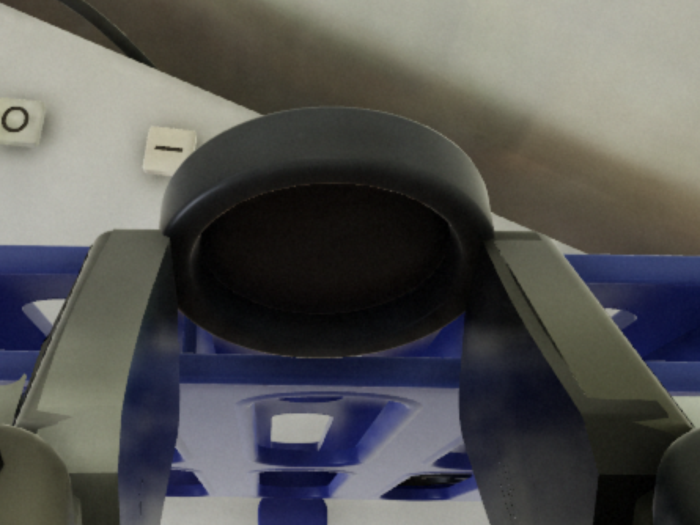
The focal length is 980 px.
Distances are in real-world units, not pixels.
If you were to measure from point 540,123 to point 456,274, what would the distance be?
1.112 ft

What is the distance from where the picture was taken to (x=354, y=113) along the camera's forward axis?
8.3cm

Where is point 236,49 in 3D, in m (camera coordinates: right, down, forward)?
(-0.057, -0.108, 0.488)

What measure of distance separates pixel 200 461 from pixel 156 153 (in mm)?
201

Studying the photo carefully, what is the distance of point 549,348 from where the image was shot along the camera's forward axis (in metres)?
0.070

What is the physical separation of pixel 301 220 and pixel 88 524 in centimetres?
3.9

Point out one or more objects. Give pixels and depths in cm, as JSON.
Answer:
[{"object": "black disc", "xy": [301, 223], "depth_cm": 9.0}]

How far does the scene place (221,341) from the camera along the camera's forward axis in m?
0.150

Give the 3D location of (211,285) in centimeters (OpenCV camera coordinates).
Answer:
(-1.4, 0.2, 9.7)

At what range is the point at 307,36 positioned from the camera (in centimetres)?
44.4

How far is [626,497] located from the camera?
2.33 inches

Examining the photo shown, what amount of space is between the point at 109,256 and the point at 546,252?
3.8cm

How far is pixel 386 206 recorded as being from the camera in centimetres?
8.9

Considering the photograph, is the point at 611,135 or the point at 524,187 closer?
the point at 611,135

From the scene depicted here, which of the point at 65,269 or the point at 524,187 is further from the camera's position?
the point at 524,187

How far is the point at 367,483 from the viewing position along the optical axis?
245mm

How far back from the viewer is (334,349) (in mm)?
103
